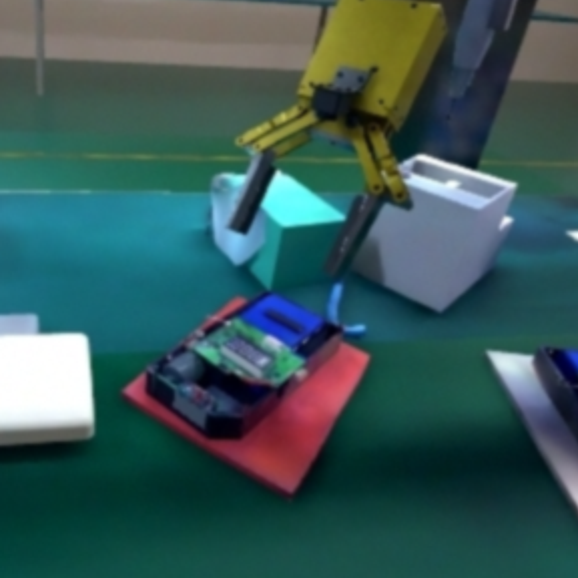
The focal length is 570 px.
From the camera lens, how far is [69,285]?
0.650 metres

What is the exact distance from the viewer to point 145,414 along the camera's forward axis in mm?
513

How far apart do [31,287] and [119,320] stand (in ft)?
0.395

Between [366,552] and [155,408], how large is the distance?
0.649 ft

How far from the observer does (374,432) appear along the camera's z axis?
0.563 metres

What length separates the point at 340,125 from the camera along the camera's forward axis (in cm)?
48.6

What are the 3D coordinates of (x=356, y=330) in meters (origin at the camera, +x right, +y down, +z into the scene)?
(0.066, 0.043, 0.675)

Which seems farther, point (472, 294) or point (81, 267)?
point (472, 294)

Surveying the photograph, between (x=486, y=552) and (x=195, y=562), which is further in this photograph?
(x=486, y=552)

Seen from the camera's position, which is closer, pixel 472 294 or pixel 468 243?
pixel 468 243

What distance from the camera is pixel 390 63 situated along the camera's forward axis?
46.7 centimetres

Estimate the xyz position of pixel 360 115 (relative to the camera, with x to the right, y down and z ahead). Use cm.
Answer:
(5.3, -14.2, 48.1)

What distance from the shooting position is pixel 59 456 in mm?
452

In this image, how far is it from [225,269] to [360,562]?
1.305 ft

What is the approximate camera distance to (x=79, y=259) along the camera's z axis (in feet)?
2.305

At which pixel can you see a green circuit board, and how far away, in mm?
[257, 354], 521 mm

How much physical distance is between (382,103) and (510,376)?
34.3cm

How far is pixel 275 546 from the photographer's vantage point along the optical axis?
44.0 centimetres
